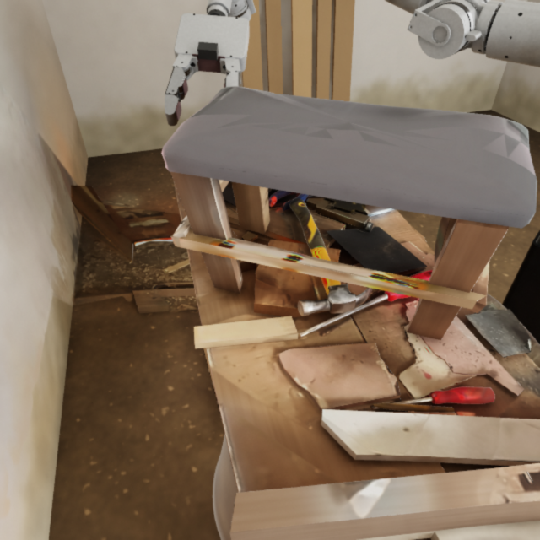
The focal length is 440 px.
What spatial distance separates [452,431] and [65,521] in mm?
1291

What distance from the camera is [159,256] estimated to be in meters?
2.275

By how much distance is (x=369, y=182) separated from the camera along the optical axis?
1.454ft

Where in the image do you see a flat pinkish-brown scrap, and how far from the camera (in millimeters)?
[326,370], 584 millimeters

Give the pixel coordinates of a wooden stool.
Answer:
[482,165]

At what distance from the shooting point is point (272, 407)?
0.550 metres

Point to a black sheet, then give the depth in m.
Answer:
(380,252), 0.766 m

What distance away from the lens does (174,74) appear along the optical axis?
36.15 inches

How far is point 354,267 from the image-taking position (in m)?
0.560

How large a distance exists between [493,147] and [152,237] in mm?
2118

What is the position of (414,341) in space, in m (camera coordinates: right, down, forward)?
(0.210, 0.103, 0.636)

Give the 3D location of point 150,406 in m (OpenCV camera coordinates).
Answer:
(-0.440, 0.502, 1.615)

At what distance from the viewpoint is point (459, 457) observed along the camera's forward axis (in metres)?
0.485

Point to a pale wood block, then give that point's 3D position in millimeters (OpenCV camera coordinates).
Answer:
(283, 326), at (20, 82, 643)

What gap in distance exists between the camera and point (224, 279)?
2.278 feet

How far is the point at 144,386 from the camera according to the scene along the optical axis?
167.8 centimetres

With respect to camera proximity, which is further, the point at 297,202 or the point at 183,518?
the point at 183,518

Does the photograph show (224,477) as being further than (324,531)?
Yes

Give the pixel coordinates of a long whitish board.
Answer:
(428, 439)

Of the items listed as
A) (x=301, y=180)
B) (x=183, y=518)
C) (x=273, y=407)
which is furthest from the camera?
(x=183, y=518)

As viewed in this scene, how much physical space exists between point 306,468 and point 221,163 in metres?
0.353

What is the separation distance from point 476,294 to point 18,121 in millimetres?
1785
